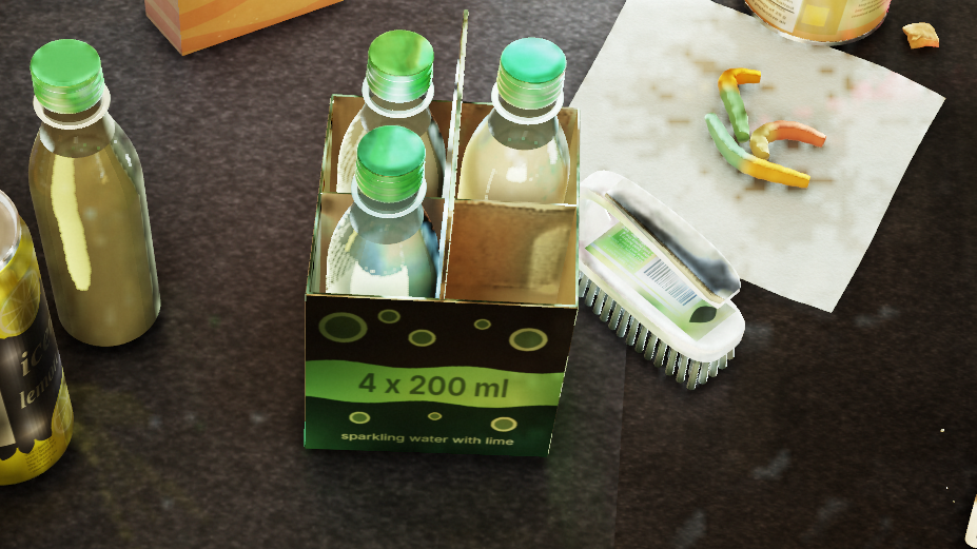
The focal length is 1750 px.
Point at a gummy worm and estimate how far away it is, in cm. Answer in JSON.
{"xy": [790, 132], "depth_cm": 89.5}
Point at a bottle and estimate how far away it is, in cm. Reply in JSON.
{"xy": [520, 64], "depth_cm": 69.9}
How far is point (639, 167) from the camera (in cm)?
88.9
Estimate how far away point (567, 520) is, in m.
0.773
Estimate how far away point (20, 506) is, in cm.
76.3
